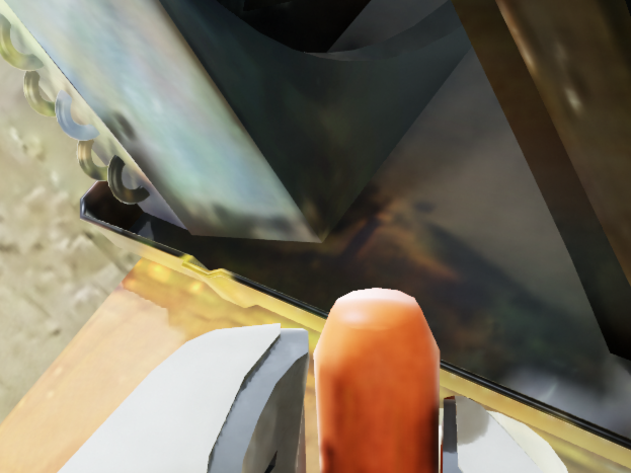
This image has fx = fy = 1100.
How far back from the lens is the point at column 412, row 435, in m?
0.128 m.
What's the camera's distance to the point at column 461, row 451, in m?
0.121 m.
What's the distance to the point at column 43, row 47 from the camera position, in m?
0.483 m.
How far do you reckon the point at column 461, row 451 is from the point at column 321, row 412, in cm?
1.9 cm.
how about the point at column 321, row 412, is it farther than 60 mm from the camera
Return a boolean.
True
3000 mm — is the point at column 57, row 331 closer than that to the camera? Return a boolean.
True
